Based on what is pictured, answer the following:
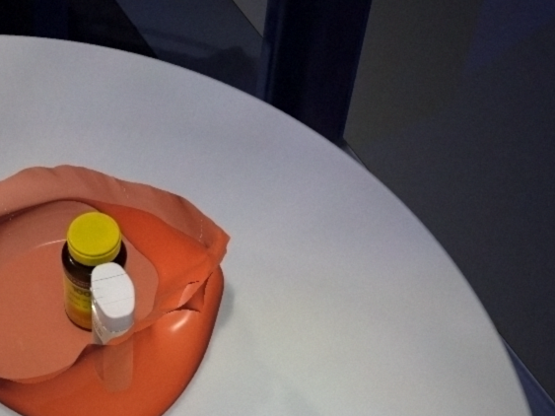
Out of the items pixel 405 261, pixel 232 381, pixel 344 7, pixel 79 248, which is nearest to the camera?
pixel 79 248

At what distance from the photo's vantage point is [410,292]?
1144mm

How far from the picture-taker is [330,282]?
44.95 inches

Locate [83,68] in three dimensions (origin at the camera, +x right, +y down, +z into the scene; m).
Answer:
(-0.179, -0.129, 1.253)

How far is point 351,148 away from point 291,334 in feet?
5.014

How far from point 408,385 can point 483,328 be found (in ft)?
0.285

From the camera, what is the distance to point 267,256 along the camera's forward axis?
45.31 inches

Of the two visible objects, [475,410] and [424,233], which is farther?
[424,233]

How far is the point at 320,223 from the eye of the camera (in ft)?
3.859

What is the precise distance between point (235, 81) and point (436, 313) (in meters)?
1.610

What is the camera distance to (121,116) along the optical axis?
122.4cm

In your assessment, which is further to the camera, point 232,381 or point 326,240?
point 326,240

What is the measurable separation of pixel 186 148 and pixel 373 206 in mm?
173

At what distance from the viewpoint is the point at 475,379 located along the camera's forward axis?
3.611 feet

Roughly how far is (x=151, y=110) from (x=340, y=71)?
4.141 ft

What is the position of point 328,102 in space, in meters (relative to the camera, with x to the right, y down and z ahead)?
(0.095, -0.196, 2.517)

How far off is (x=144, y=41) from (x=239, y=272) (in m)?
1.675

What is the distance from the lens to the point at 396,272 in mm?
1154

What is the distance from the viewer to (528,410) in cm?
108.8

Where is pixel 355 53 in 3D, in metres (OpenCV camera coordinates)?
(0.140, -0.277, 2.444)

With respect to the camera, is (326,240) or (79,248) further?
(326,240)

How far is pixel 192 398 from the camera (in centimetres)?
106.6

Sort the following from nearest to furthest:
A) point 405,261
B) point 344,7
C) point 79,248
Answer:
point 79,248 < point 405,261 < point 344,7
